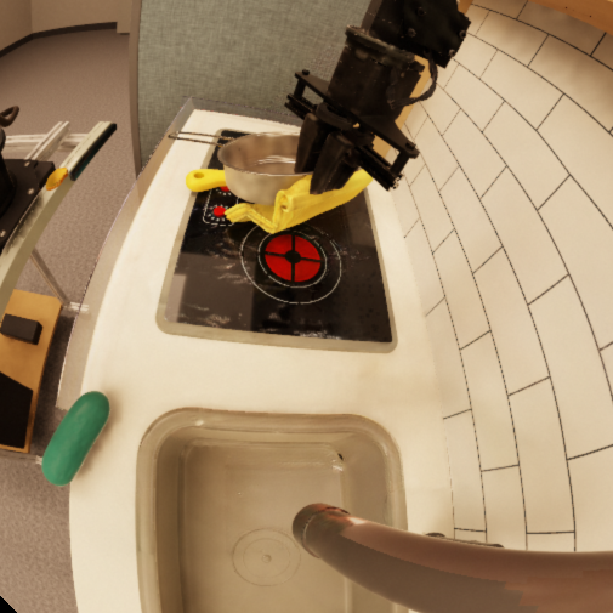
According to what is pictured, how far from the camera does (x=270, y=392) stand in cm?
20.5

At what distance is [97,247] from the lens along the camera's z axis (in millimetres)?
880

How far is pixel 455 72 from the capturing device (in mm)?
224

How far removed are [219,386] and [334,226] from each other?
0.614ft

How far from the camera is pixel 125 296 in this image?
0.672 feet

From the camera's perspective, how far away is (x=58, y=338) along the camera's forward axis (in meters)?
0.706

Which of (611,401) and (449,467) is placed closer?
(611,401)

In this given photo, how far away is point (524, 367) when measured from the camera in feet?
0.520

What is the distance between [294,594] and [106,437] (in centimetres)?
19.8

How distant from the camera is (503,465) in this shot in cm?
15.8

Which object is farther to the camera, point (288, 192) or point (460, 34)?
point (288, 192)

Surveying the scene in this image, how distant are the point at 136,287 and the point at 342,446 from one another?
0.213m

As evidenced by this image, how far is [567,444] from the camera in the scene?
11.5 cm

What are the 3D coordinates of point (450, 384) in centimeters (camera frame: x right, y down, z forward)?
(11.9, 6.6, 22.8)

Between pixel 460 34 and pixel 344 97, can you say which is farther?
pixel 344 97

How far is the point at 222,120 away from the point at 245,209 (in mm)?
220

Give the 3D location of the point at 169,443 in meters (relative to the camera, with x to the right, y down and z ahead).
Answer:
(-0.091, 0.092, 0.176)
